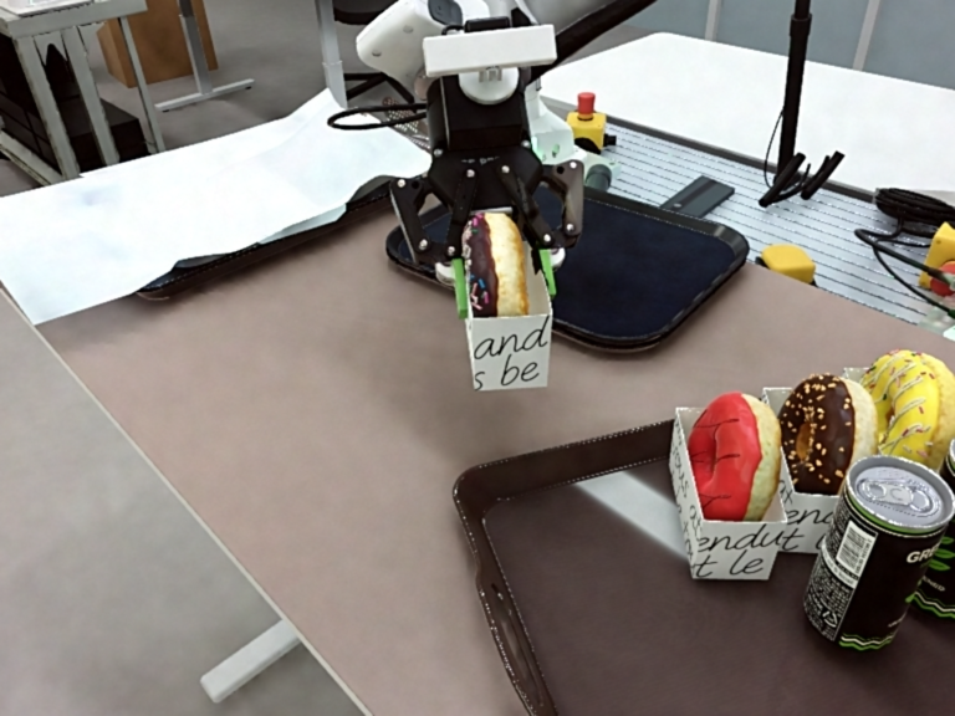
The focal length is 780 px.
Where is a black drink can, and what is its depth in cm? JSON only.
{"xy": [866, 540], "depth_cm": 40.7}
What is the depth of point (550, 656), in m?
0.47
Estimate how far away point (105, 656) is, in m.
1.48
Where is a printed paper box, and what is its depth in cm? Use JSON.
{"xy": [719, 545], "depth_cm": 48.9}
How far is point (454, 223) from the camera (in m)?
0.54
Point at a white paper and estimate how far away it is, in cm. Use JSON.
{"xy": [256, 192], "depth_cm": 100.7}
